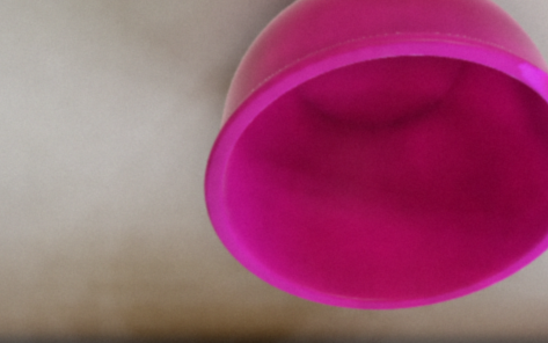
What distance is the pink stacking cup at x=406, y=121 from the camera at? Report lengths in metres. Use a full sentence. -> From the lens, the pink stacking cup at x=406, y=121 is about 0.195 meters away.
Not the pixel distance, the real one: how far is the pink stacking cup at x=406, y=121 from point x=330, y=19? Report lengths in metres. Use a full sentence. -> Taking depth into account, the pink stacking cup at x=406, y=121 and point x=330, y=19 are 0.049 meters apart.
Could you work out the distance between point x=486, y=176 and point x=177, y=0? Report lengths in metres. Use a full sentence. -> Between point x=486, y=176 and point x=177, y=0, the distance is 0.063 meters.
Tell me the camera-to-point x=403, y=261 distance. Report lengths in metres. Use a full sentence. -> From the lens, point x=403, y=261 is about 0.186 meters away.
